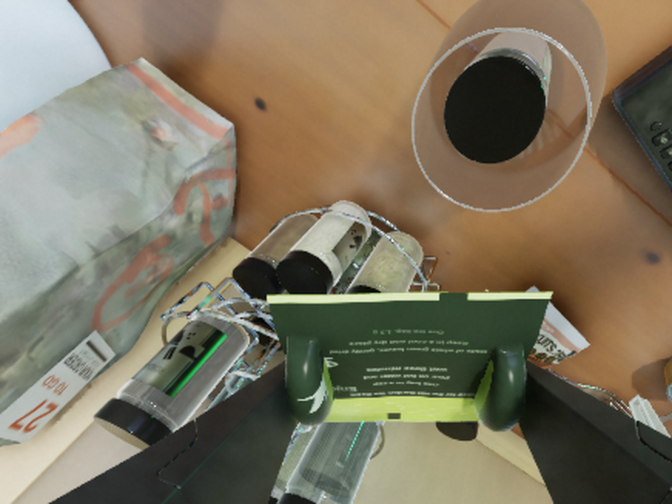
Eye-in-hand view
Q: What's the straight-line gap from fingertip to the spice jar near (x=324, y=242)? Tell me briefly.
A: 17.4cm in a straight line.
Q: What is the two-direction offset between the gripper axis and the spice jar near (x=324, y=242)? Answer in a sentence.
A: It's 5.6cm to the left and 2.5cm down in the gripper's frame.
